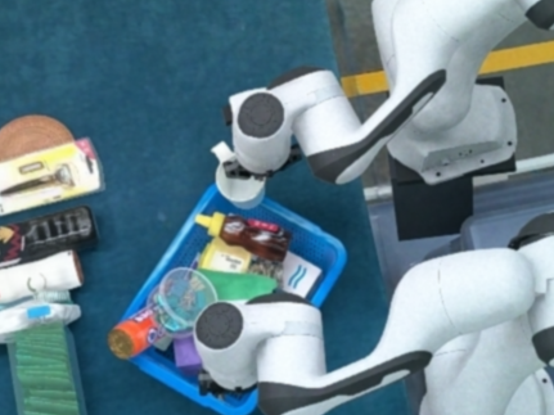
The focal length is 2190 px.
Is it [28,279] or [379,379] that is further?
[28,279]

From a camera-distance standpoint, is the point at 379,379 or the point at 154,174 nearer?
the point at 379,379

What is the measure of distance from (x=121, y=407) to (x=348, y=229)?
0.490m

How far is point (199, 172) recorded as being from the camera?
3.788m

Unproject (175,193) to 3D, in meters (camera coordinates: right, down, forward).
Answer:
(-0.176, -0.024, 3.779)

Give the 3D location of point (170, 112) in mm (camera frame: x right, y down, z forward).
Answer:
(-187, -167, 3831)

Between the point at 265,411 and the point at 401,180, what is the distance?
0.798 m

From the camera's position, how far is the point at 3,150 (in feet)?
12.566

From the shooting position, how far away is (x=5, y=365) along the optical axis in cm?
370.1

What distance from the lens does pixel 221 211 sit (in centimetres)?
370.4

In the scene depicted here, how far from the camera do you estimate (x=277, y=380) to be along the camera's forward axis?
3021 mm

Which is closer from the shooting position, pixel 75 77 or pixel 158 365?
pixel 158 365

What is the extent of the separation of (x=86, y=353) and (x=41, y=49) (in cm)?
57.5

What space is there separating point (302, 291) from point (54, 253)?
43.3cm

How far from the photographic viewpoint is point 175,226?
3758mm

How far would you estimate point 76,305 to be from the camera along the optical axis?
3.717 m

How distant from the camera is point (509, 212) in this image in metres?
3.685
